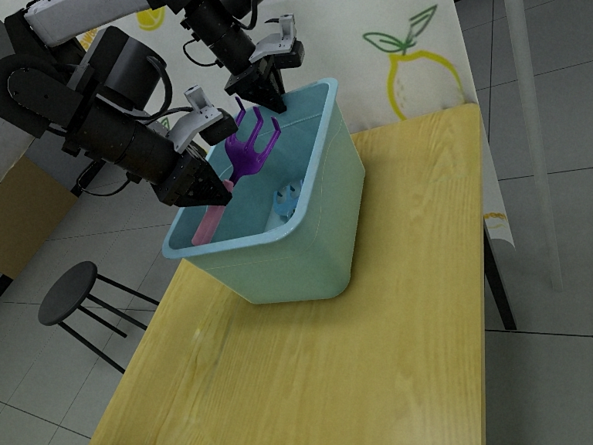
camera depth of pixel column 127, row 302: 221.8 cm
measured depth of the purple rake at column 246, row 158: 53.8 cm
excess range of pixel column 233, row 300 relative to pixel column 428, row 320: 19.5 cm
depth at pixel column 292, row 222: 44.3 cm
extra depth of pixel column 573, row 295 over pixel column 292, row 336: 54.0 cm
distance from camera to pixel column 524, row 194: 138.4 cm
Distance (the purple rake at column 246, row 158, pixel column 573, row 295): 105.4 cm
